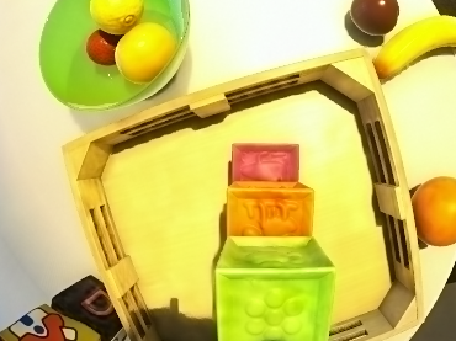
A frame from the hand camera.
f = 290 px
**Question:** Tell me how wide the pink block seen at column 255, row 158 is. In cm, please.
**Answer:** 3.0 centimetres

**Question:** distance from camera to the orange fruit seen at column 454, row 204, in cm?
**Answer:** 21.0 centimetres

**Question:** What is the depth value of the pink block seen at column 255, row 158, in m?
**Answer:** 0.227 metres

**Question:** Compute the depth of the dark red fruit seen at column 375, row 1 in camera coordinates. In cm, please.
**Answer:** 22.3 centimetres

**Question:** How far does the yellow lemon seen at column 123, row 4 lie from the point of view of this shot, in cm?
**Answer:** 20.3 centimetres

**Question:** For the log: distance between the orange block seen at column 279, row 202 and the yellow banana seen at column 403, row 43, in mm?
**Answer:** 211 millimetres

